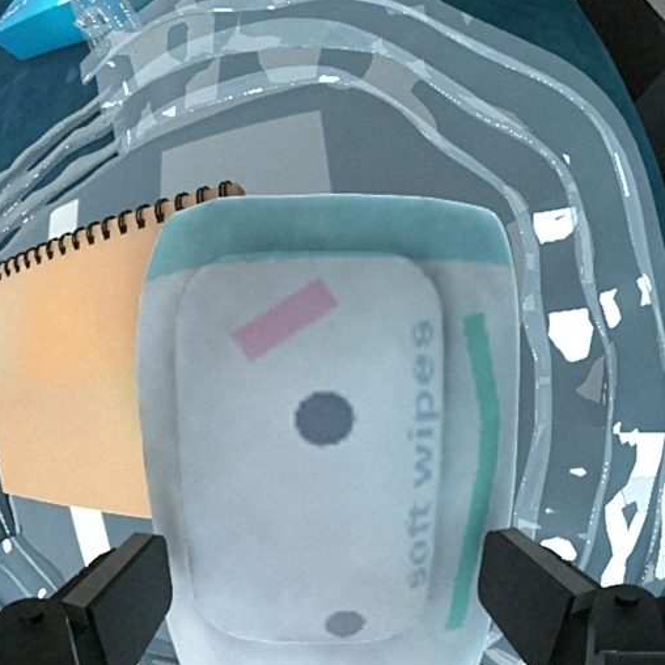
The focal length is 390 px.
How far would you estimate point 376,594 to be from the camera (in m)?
0.08

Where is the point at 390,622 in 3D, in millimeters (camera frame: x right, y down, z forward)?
(17, 77, 83)

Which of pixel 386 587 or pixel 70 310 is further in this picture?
pixel 70 310

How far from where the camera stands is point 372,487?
0.09m

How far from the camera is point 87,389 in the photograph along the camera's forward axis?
0.16 meters

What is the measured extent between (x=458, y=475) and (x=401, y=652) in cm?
5.8

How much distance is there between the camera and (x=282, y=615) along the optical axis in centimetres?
8.2

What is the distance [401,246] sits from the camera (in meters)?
0.09

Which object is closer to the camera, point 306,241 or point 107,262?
point 306,241

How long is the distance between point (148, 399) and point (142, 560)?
4.1 cm

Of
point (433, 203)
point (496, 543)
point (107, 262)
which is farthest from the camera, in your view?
point (107, 262)

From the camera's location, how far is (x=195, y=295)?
0.09 m

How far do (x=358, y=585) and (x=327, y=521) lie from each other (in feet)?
0.07

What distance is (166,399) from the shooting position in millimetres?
89

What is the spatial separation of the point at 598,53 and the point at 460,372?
21.5cm

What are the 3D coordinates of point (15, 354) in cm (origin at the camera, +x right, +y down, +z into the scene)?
(-18.2, 0.9, 17.0)

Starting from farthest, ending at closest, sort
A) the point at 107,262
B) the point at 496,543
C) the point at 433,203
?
the point at 107,262
the point at 433,203
the point at 496,543

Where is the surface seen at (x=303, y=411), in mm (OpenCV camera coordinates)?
(-7, 18, 86)

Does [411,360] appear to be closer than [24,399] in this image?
Yes

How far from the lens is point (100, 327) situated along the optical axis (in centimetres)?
16.0

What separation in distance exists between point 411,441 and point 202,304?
0.06 metres

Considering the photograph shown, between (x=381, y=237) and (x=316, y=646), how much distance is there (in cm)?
11.3

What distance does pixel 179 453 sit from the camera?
0.277 feet
